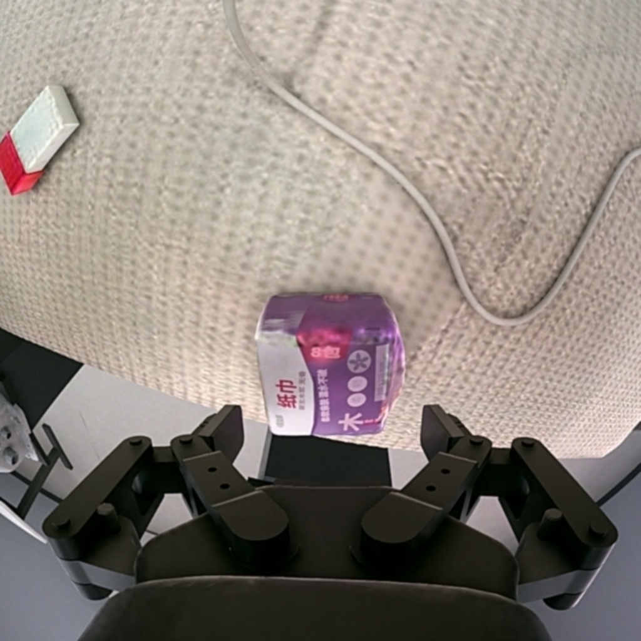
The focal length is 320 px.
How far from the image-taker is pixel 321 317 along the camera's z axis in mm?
150

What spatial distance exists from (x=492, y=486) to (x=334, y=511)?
0.197ft

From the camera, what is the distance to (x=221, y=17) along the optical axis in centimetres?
9.9

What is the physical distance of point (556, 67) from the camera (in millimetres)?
98

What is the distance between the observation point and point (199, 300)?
18.3 centimetres

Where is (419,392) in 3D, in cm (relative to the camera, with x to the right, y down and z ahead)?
(7.0, 5.1, 21.4)

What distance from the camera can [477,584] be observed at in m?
0.04

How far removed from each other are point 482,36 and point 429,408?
18.5cm

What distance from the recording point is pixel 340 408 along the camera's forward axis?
0.16 meters

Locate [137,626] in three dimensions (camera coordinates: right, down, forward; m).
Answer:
(-0.018, 0.030, 0.017)

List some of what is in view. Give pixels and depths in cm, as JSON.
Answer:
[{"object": "thin cable", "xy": [235, 32], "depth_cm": 7.6}, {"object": "red-white block", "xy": [41, 117], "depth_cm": 10.6}]

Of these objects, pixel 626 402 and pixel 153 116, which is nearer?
pixel 153 116

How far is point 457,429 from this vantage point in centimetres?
10.8

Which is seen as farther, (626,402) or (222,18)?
(626,402)

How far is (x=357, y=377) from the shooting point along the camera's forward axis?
150mm

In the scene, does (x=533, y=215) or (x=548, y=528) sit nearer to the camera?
(x=548, y=528)

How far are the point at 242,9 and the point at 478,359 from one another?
0.818ft

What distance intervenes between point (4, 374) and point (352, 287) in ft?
1.44
